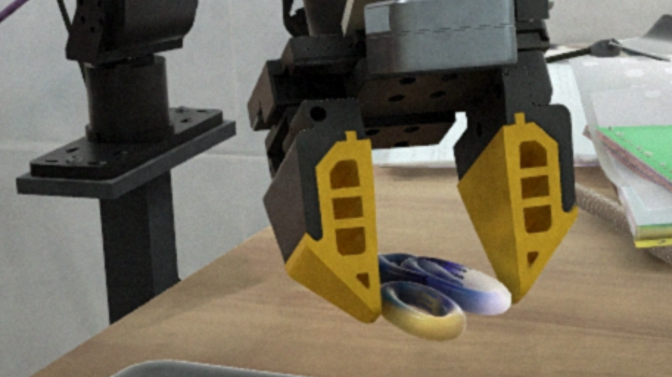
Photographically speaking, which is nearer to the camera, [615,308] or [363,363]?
[363,363]

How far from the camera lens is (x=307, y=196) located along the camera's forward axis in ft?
1.97

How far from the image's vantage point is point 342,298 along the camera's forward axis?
61.5 cm

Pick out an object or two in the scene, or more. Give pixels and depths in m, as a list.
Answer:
- scissors (400, 286): 0.627 m

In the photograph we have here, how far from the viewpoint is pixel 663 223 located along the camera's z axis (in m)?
1.03

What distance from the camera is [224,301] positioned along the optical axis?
101.1cm

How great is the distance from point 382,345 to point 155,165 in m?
0.43

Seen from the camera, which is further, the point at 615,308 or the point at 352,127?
the point at 615,308

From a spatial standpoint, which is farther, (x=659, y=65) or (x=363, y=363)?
(x=659, y=65)

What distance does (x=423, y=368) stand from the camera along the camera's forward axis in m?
0.89

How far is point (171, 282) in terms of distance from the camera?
1.38m

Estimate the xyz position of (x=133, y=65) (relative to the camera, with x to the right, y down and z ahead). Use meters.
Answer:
(-0.153, -0.093, 1.317)

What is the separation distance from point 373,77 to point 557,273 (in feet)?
1.47

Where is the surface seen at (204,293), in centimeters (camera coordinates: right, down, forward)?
(-7.8, 6.2, 102.6)

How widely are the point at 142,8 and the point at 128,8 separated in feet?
0.04

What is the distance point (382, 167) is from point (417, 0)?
714 millimetres

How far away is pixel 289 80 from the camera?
0.63 metres

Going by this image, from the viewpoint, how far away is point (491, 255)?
64.6cm
